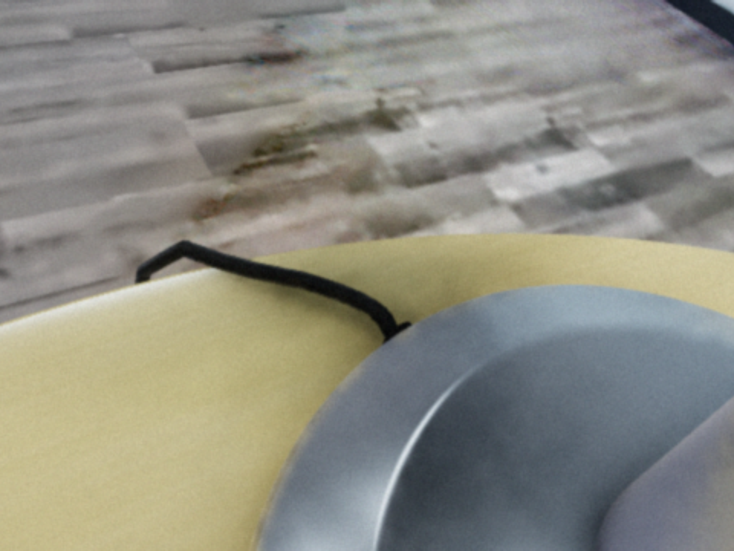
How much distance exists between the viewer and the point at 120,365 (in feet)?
0.48

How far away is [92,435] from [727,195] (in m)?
1.62

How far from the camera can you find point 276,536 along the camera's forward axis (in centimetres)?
10.4

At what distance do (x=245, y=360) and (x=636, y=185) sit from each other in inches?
57.79

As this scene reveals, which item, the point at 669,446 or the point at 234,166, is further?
the point at 234,166

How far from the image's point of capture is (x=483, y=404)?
116 mm

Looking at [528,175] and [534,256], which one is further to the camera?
[528,175]

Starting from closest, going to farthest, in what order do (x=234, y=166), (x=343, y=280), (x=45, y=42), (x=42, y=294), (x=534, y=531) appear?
1. (x=534, y=531)
2. (x=343, y=280)
3. (x=42, y=294)
4. (x=234, y=166)
5. (x=45, y=42)

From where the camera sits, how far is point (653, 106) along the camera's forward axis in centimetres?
170.8

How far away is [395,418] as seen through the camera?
11.5 centimetres

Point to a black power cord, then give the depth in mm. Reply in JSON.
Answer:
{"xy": [309, 282], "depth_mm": 158}

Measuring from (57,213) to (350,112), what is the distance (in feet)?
2.19

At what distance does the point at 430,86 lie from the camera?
164.0cm

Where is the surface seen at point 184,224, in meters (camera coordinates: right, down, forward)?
(-0.334, -0.094, 1.204)

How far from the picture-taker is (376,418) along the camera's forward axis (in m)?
0.12

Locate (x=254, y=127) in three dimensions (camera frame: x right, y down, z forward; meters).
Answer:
(-0.246, -0.325, 1.432)

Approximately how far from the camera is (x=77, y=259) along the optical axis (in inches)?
44.08

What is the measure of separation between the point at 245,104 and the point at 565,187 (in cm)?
74.9
